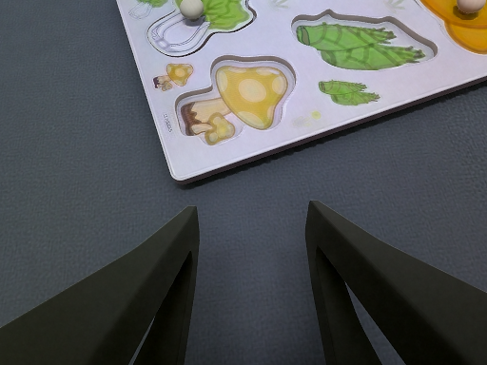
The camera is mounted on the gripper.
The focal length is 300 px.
- hand lateral shift for the white vegetable puzzle board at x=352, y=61 (m): 0.06 to the right
- required lateral move for the spot at x=407, y=243: right
- the spot at x=20, y=226 left or right of hand: left
